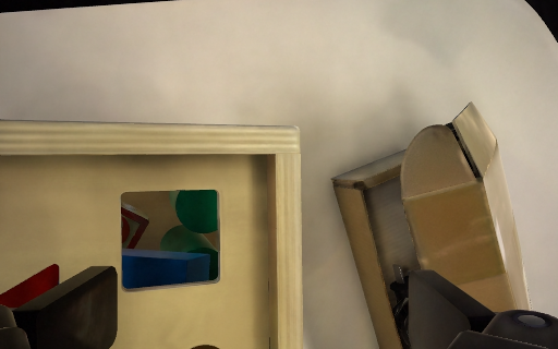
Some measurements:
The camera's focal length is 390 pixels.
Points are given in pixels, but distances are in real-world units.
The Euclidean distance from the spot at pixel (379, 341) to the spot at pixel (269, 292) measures 21 cm.
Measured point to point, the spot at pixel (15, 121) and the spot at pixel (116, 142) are 3 cm apart.
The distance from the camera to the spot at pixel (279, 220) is 14 cm.
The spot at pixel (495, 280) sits 21 cm from the camera.
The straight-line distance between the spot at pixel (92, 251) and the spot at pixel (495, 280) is 20 cm.
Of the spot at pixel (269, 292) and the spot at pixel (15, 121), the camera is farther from the spot at pixel (269, 292).
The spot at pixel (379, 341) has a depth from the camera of 32 cm.
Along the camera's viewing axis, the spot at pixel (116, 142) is 12 cm out.
